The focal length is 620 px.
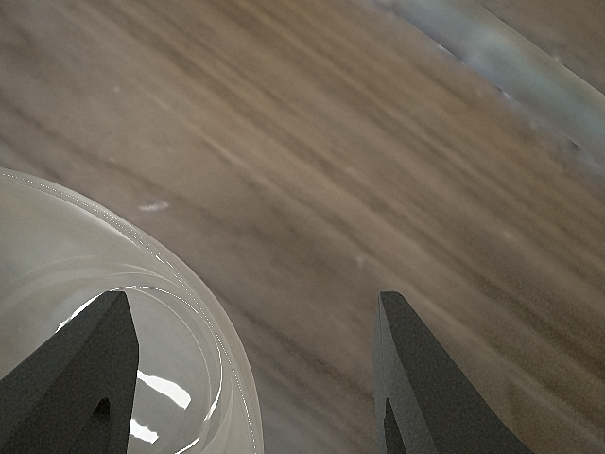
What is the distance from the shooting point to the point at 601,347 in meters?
0.190

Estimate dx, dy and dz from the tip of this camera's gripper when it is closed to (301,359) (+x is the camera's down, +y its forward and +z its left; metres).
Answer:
(0.027, 0.096, -0.007)

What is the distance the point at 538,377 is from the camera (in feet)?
0.620

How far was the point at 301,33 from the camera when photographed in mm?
197

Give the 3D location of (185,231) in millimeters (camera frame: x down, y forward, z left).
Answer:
(1, 193, 36)

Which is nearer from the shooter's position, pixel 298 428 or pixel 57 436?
pixel 57 436

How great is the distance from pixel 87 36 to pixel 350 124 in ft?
0.290

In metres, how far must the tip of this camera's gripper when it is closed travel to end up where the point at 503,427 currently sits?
0.045

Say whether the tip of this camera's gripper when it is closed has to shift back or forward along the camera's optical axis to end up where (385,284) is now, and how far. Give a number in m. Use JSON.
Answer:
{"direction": "forward", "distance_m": 0.097}

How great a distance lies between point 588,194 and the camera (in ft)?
0.633

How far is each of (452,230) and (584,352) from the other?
0.055 meters

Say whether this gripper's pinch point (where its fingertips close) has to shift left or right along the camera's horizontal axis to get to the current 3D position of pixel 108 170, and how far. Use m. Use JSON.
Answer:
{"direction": "left", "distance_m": 0.054}

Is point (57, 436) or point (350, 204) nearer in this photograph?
point (57, 436)

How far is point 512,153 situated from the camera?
0.194 meters

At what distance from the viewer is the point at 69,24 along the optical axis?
0.198m

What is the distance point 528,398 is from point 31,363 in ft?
0.524

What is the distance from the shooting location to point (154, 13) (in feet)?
0.649

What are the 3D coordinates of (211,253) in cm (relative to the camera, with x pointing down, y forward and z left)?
(0.8, 19.2, 2.8)

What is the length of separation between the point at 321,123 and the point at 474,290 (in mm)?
70

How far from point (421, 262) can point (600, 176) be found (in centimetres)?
6.3

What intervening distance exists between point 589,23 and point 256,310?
0.139 metres

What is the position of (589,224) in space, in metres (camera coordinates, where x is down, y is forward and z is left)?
(-0.001, 0.192, -0.089)

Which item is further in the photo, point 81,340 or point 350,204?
point 350,204

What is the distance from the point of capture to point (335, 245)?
0.631 ft

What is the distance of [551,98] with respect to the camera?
0.195m
